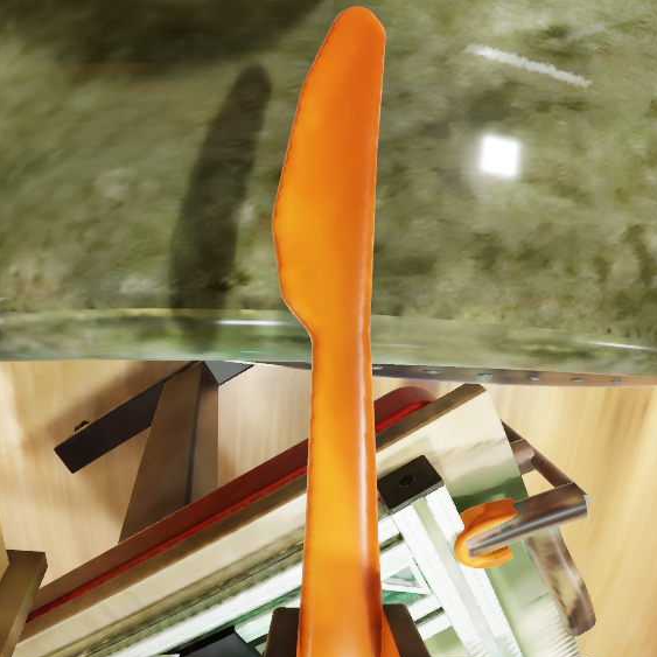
So which is further, the orange plastic knife near column 342, row 577 or the spot at pixel column 102, row 430?
spot at pixel column 102, row 430
So which is further, the spot at pixel column 280, row 631 or the spot at pixel column 483, row 355?
spot at pixel column 483, row 355
So which is further, the spot at pixel column 610, row 516 or the spot at pixel column 36, row 445?
spot at pixel column 610, row 516
